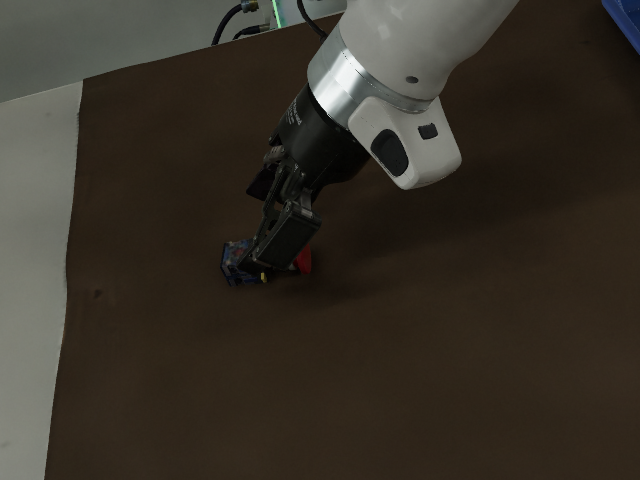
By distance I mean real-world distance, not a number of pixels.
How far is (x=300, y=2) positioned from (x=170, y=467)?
403mm

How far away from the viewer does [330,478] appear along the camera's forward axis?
563mm

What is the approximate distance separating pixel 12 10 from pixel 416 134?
50.48 inches

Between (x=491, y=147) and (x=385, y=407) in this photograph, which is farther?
(x=491, y=147)

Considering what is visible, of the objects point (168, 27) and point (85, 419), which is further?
point (168, 27)

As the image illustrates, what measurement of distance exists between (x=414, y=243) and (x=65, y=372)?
334 mm

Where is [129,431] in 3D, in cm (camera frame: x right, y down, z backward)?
(-15.5, 15.6, -62.5)

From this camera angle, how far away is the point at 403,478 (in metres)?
0.552

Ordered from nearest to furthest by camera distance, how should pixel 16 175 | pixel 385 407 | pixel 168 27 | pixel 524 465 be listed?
1. pixel 524 465
2. pixel 385 407
3. pixel 16 175
4. pixel 168 27

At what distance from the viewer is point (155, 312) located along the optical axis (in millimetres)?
710

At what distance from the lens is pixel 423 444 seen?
56.8 cm

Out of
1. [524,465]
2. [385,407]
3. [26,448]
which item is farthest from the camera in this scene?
[26,448]

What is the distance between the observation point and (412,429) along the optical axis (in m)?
0.578

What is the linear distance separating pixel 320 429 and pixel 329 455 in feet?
0.078

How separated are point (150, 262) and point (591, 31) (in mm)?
561

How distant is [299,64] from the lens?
37.56 inches

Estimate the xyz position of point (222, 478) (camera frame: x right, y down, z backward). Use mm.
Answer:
(-74, 180, -580)

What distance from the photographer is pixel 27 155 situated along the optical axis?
3.062 ft

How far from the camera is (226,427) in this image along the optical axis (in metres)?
0.610

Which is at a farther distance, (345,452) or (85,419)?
(85,419)

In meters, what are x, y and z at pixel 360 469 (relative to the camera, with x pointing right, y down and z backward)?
(0.030, 0.168, -0.563)

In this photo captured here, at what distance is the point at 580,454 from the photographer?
0.539 metres

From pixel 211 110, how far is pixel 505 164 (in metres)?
0.362
